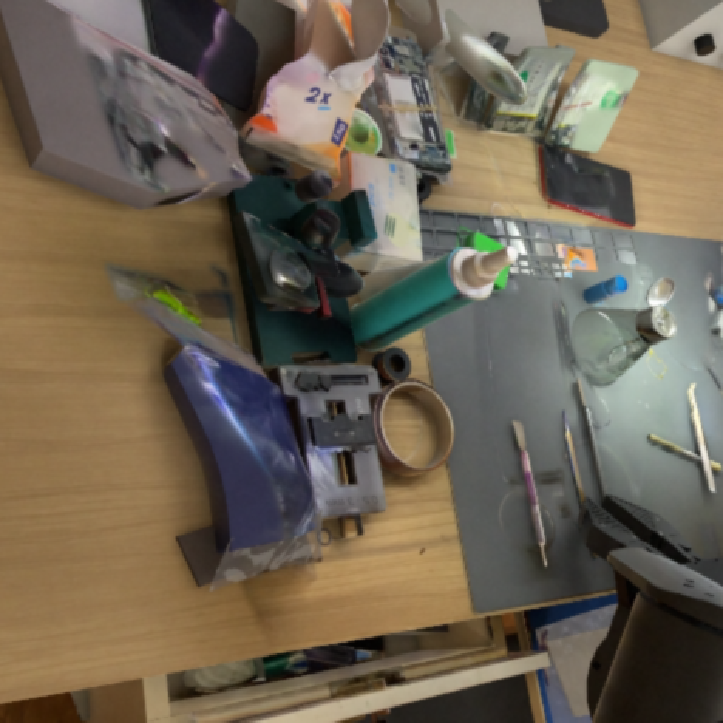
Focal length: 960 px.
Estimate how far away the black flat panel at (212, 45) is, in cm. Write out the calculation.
Actual size ≈ 11.0 cm
Edges: (148, 2), (256, 75)
Size in the image = √((256 - 148)² + (75 - 2)²) = 130 px
Distance from the camera = focal length · actual size / size in the image = 960 · 11.0 / 130 = 81.2 cm
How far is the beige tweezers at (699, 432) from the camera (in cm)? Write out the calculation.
Actual size ≈ 12.0 cm
Edges: (690, 387), (711, 492)
Size in the image = √((711 - 690)² + (492 - 387)²) = 107 px
Distance from the camera = focal length · actual size / size in the image = 960 · 12.0 / 107 = 107.7 cm
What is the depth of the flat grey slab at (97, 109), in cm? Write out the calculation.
Actual size ≈ 12.9 cm
Edges: (60, 179), (132, 45)
Size in the image = √((132 - 60)² + (179 - 45)²) = 152 px
Distance from the camera = focal length · actual size / size in the image = 960 · 12.9 / 152 = 81.5 cm
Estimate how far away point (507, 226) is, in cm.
101.4
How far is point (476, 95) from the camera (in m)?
1.015
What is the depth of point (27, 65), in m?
0.733
